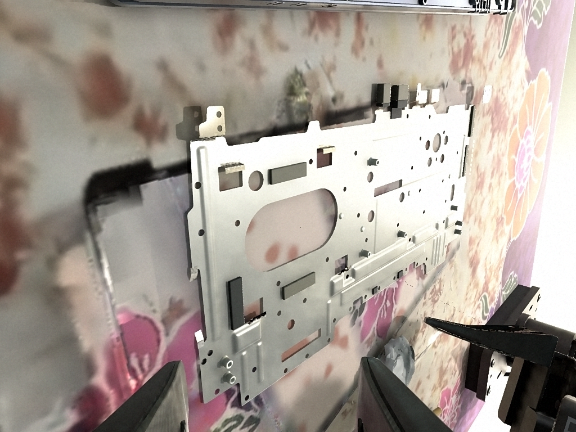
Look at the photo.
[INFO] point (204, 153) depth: 16 centimeters
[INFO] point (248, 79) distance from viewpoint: 17 centimeters
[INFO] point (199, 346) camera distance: 18 centimeters
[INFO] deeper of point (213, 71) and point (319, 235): point (319, 235)
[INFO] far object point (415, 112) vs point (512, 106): point (512, 106)
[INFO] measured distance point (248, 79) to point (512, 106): 35 centimeters
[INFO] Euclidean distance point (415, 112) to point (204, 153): 17 centimeters
